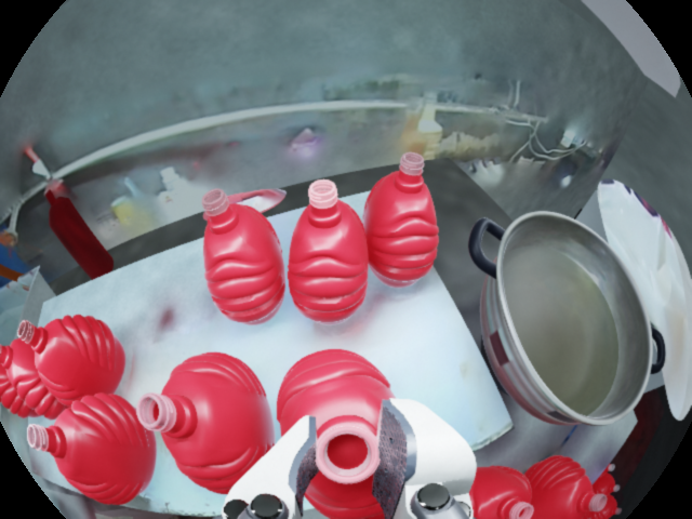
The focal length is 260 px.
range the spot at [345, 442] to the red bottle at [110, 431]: 24cm
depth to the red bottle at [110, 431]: 14cm
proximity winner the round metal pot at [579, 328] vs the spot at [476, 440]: the spot at [476, 440]
